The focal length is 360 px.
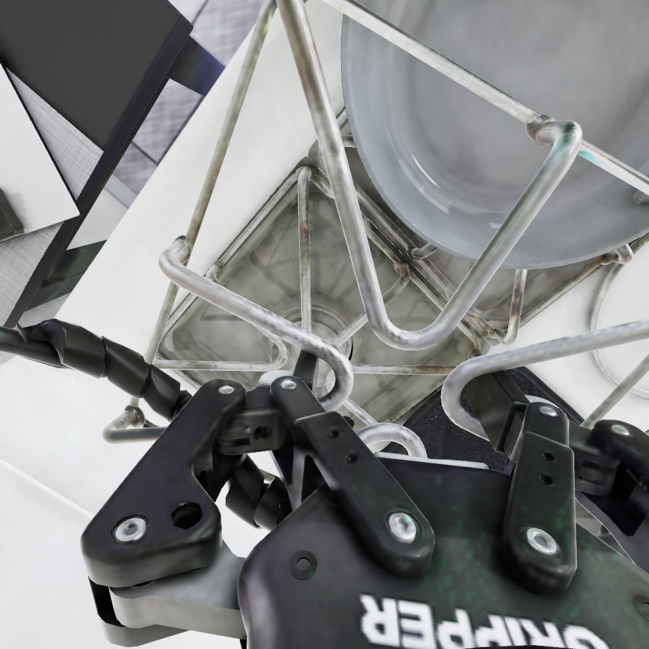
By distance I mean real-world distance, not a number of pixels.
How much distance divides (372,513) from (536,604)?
3.1 cm

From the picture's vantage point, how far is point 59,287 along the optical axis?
2.040 ft

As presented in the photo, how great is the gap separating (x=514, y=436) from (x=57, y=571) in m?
0.263

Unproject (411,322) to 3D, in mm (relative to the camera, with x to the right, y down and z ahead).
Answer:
(80, -1, 332)

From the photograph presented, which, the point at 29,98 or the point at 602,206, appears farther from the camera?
the point at 29,98

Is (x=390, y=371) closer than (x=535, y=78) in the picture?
No

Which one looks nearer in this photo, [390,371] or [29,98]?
[390,371]

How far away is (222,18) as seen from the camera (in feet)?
3.184

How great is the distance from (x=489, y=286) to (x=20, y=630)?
0.384 m

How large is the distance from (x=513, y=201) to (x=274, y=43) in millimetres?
183

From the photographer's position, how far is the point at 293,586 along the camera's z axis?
0.200 feet

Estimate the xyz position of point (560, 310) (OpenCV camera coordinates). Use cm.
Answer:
(19.4, -1.2, 29.7)

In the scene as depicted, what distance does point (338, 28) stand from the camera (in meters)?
0.231

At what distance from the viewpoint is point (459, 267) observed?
31.0 cm

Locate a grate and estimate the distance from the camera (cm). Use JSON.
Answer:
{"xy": [572, 144], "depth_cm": 10.9}

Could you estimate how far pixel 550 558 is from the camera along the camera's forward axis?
0.209 ft

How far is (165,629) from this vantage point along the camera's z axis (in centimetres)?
7.1

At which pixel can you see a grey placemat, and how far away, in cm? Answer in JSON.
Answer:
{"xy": [70, 158], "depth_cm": 42.7}

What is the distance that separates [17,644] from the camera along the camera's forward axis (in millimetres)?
189
